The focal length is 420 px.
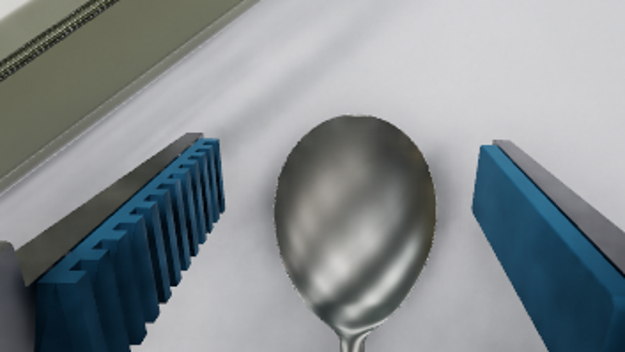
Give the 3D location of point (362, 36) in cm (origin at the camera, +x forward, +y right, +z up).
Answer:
(11.7, 1.5, 4.1)

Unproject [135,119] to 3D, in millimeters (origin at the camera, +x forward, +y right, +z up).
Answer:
(118, -47, 16)

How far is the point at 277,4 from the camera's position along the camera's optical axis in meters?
0.122

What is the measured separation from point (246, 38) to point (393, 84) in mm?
44

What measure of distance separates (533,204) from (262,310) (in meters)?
0.070

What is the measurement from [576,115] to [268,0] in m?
0.093

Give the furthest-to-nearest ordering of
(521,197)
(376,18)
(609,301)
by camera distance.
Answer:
(376,18) > (521,197) > (609,301)

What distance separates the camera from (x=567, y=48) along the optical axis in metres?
0.109

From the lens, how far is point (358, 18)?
0.387 ft

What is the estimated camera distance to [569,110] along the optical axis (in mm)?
106

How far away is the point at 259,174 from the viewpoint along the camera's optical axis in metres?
0.111

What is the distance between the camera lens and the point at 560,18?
0.366ft

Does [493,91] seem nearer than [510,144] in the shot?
No

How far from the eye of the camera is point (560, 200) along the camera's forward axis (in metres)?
0.057

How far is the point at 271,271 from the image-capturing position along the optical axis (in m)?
0.106

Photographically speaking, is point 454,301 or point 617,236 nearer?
point 617,236

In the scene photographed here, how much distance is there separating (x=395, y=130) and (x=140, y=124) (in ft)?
0.230
